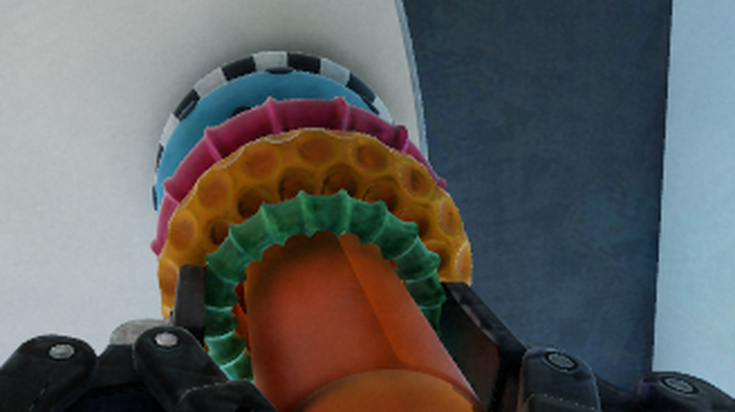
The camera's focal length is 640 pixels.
> What is the distance between the camera and point (157, 375), in centimeters? No need to be exact. Return JSON.
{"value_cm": 10}
> What is the distance between the camera and point (339, 345), in centimeters? No need to be exact. Return JSON.
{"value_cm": 11}
> What is the distance between the camera and point (249, 61), in centimeters? No need to be exact. Return JSON.
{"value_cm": 25}
> What is the distance between the camera and point (88, 113), in centimeters? No need to be exact. Return JSON.
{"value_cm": 26}
